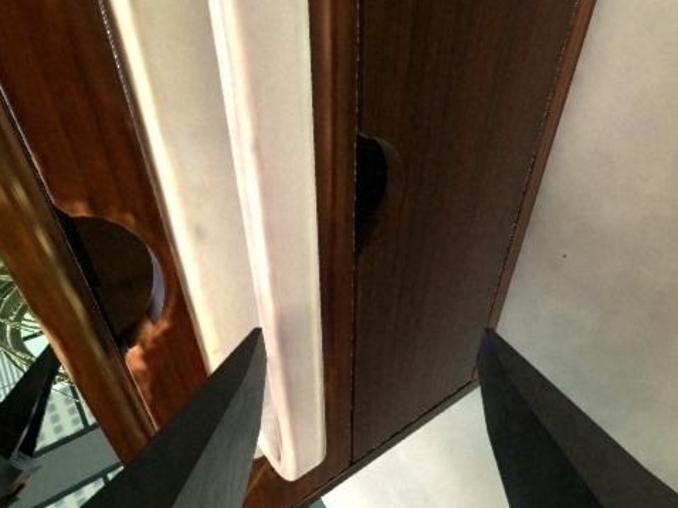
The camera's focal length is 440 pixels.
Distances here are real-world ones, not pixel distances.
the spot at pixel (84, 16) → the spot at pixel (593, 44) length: 18 centimeters.
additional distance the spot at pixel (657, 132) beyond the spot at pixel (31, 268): 7 centimeters.
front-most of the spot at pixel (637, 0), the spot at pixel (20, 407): The spot at pixel (637, 0).
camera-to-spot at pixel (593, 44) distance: 18 centimeters.
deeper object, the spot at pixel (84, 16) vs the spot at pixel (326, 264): The spot at pixel (326, 264).
